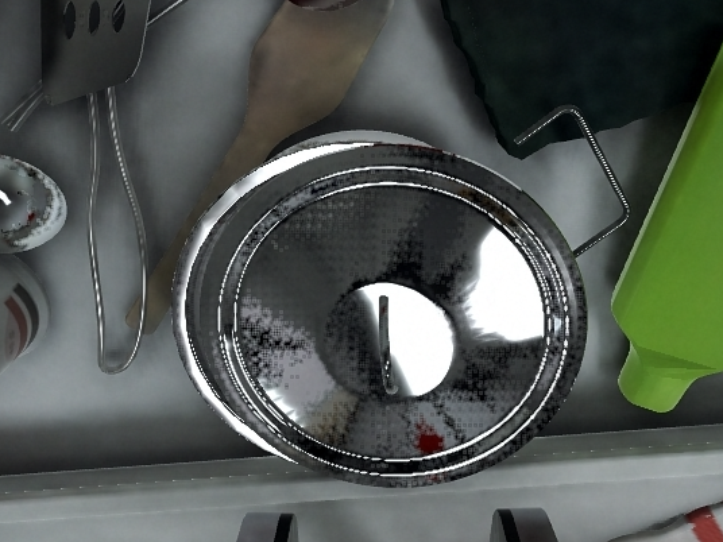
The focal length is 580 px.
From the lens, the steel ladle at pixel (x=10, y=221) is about 163 mm away.
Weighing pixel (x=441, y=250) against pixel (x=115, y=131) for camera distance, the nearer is pixel (x=441, y=250).
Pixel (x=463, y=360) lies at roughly 145 mm from the camera.
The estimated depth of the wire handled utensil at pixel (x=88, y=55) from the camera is 151 mm.
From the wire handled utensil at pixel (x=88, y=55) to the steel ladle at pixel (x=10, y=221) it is 52 mm.
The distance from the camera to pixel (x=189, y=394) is 208 mm.
